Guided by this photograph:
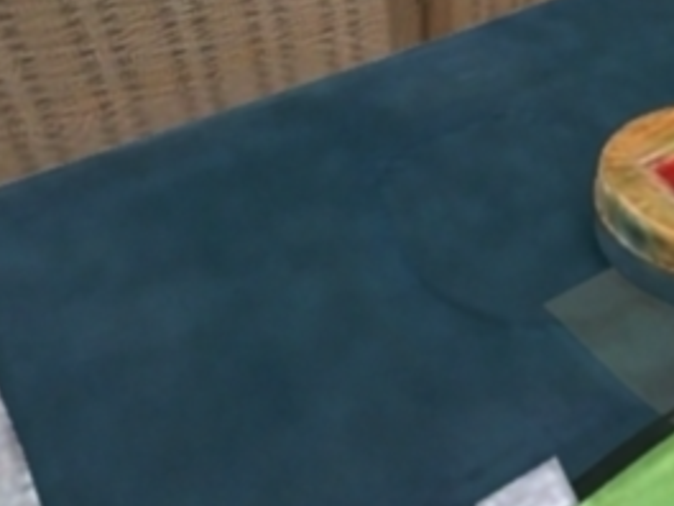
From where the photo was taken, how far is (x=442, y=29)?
0.76 meters

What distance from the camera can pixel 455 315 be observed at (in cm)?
21.1

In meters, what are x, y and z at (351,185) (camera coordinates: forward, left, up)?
(0.265, -0.006, 0.022)

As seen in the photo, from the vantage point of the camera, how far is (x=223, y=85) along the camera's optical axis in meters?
0.61

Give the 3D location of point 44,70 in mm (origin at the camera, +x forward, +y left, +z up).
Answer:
(512, 175, 110)

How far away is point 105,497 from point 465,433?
3.29 inches

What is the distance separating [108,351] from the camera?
217mm

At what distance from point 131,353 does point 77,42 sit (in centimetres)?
35.8

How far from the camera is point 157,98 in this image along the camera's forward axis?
1.881ft

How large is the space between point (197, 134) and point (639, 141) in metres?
0.16

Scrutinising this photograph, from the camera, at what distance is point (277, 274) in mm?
234

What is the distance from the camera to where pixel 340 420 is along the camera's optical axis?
188mm

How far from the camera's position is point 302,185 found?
0.27 meters

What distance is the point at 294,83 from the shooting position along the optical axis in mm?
655

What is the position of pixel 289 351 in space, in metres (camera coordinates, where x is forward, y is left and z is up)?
(0.208, 0.012, -0.027)
